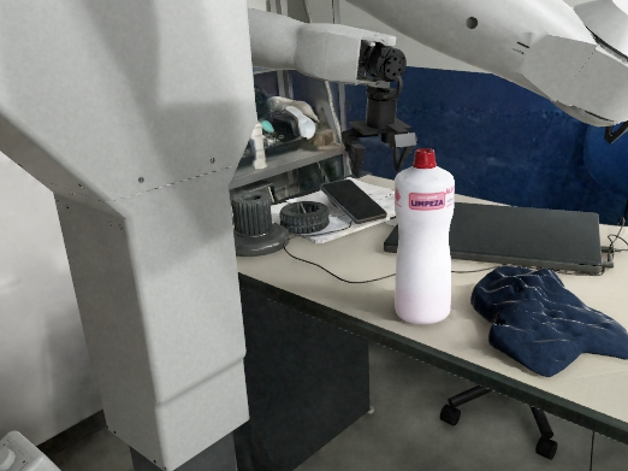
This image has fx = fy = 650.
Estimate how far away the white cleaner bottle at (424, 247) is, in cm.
95.0
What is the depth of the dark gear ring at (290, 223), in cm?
127.3
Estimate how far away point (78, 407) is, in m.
1.749
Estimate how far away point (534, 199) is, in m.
2.087
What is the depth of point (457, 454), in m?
1.752
